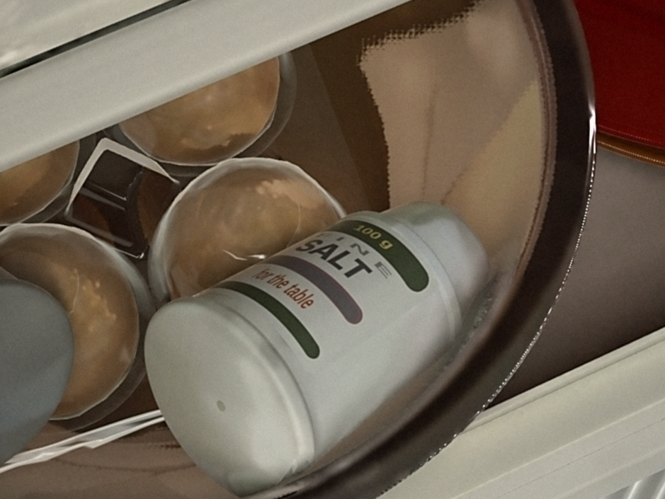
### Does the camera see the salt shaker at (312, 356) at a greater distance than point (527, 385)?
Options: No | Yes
No

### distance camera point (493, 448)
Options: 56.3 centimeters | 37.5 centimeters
37.5 centimeters

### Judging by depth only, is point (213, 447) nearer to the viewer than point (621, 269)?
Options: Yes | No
Yes

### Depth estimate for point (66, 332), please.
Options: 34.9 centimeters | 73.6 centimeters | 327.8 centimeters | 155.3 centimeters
34.9 centimeters

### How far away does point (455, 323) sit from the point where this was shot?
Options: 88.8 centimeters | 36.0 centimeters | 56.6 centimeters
36.0 centimeters

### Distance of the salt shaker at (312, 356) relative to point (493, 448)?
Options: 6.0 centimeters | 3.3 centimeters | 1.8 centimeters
6.0 centimeters

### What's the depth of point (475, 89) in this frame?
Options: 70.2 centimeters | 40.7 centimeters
40.7 centimeters

